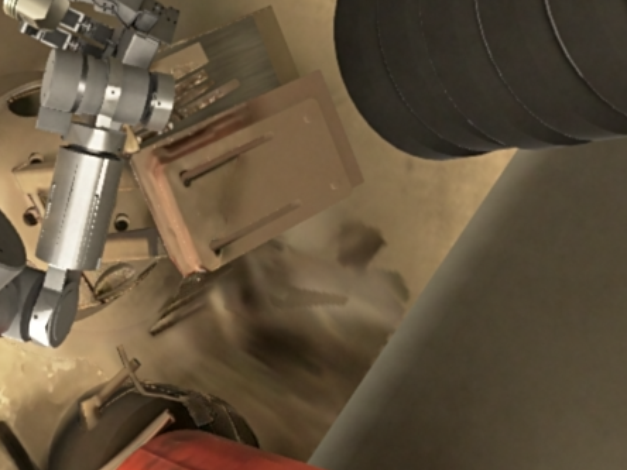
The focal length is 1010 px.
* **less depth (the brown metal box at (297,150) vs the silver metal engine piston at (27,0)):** the silver metal engine piston
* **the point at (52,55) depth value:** 1.0m
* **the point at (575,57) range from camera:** 2.3m
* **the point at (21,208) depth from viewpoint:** 2.2m
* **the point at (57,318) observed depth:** 1.0m
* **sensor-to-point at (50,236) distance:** 1.0m
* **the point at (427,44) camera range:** 2.6m
